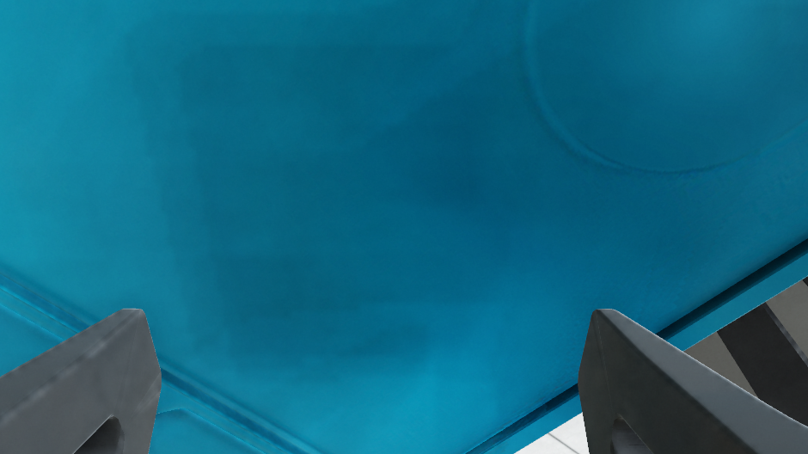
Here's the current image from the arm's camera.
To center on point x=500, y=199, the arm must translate right.
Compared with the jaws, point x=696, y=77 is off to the right.
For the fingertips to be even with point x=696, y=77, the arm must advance 1.0 inches.
